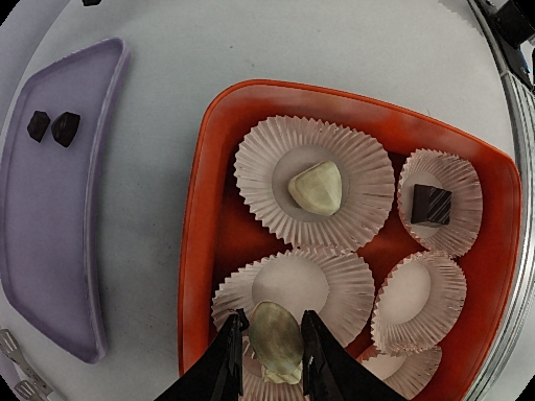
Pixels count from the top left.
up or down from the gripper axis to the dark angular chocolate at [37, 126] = up
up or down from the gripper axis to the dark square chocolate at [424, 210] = up
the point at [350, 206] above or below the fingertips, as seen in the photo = above
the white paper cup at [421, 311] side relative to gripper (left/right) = right
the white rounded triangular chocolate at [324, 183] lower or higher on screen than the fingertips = higher
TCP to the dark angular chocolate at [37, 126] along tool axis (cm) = 8.4
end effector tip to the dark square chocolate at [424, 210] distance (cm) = 10.9
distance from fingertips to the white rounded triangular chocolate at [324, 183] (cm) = 7.1
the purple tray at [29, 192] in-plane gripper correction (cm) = left by 25.6 / up by 4.3
